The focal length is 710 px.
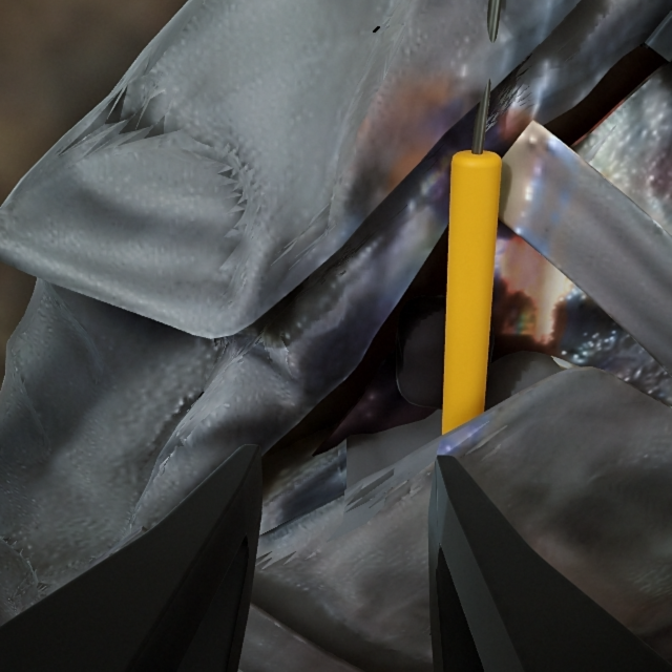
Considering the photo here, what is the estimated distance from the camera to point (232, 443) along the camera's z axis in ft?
0.625

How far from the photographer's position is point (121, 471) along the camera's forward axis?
0.214m

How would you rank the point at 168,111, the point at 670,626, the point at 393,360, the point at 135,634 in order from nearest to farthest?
the point at 135,634, the point at 168,111, the point at 393,360, the point at 670,626

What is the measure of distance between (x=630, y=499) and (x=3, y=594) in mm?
208

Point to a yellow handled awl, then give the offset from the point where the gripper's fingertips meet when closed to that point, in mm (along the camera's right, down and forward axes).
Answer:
(469, 294), offset (31, -34, 55)

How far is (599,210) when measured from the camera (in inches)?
6.38

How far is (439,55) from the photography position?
0.148 meters

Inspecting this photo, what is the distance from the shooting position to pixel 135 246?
16.1 cm

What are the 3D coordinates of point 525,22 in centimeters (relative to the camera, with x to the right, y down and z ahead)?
(4.0, -6.6, 15.0)

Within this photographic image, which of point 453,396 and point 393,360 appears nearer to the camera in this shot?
point 453,396

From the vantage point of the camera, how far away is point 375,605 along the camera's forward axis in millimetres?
217

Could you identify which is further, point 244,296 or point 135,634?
point 244,296

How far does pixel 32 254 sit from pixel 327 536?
108mm

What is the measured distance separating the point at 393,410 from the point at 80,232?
11.4cm

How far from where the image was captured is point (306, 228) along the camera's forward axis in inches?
6.24

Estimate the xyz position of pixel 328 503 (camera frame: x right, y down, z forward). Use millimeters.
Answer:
(-2, 47, 201)

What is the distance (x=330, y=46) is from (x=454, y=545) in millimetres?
106

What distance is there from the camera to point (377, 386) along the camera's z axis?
0.225m
